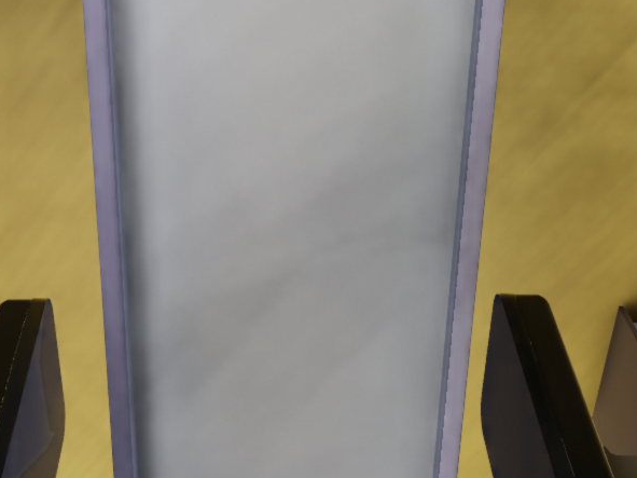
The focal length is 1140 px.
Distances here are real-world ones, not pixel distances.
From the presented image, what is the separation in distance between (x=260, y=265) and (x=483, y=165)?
22 millimetres

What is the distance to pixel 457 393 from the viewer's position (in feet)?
0.355

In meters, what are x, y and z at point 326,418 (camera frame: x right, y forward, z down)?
(0.001, 0.113, 0.018)

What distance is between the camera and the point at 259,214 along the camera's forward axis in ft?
0.337

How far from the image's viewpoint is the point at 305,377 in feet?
0.363

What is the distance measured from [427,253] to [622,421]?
0.298m

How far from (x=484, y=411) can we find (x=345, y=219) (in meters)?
0.056

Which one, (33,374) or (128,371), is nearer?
(128,371)

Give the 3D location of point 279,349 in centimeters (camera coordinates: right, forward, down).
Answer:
(-0.4, 10.9, 1.1)

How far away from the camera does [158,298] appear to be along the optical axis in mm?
106

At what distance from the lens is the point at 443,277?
4.18 inches

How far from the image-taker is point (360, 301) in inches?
4.21

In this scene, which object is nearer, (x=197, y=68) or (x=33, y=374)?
(x=197, y=68)

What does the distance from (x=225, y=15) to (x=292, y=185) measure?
0.054 ft

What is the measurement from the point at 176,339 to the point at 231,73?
27mm

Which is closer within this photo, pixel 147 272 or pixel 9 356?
pixel 147 272

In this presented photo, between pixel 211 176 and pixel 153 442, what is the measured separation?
30 mm

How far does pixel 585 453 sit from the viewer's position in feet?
0.382

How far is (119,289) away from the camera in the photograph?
0.102 metres

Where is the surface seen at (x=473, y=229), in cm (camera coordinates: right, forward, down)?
(1.4, 10.1, -0.1)

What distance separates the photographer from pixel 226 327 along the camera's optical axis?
0.108 meters
